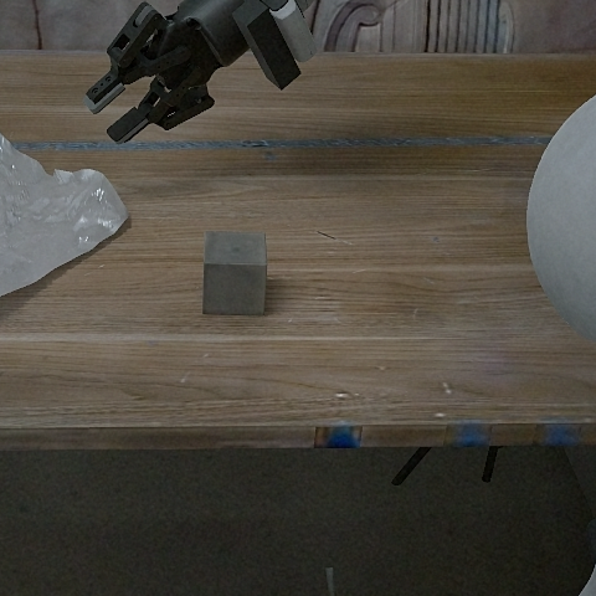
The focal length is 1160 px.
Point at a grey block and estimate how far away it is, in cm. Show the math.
Pixel: (229, 257)
Edge pixels: (234, 231), (234, 315)
Apparent size = 315 − 231 = 84 px
Physical size ≈ 7.4 cm
Distance = focal length × physical size ÷ apparent size = 1160 × 7.4 ÷ 84 = 102.2 cm
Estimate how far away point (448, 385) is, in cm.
92.9
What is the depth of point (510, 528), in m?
1.967
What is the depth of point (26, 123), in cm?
130.1
